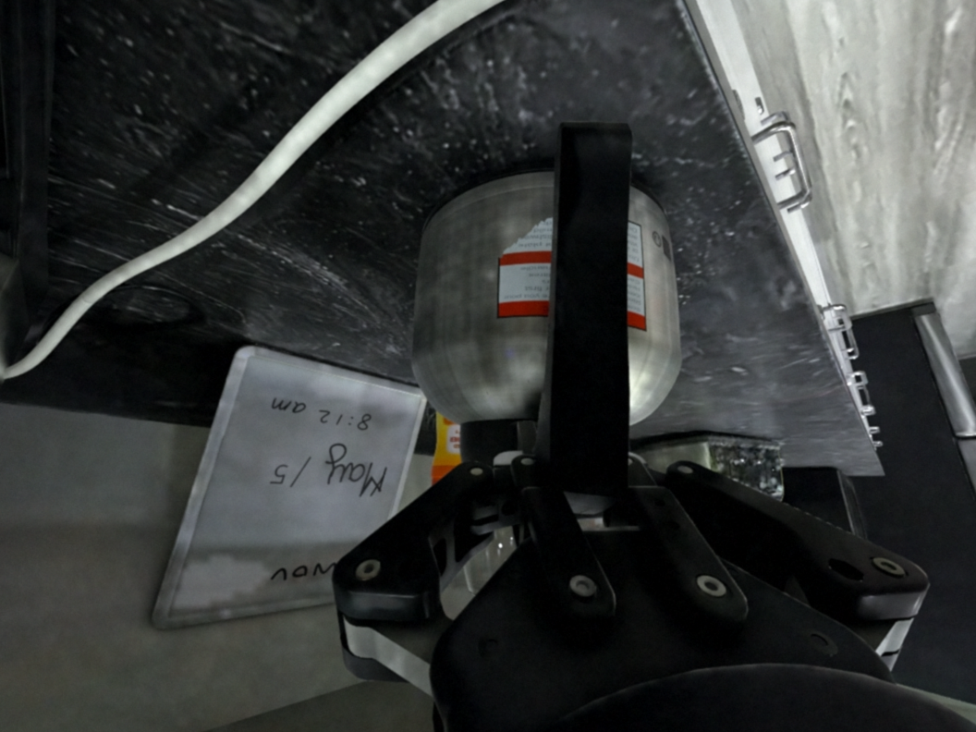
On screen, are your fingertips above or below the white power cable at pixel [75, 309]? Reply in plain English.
The fingertips appear below the white power cable at pixel [75, 309] in the photo.
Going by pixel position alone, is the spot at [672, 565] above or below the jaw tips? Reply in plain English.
In the picture, the spot at [672, 565] is below the jaw tips.
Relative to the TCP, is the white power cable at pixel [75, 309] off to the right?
no
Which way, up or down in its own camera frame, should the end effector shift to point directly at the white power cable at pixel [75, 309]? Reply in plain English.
Up, as the camera sees it.
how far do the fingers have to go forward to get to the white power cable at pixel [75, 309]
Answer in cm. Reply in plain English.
The white power cable at pixel [75, 309]: 11.3 cm.
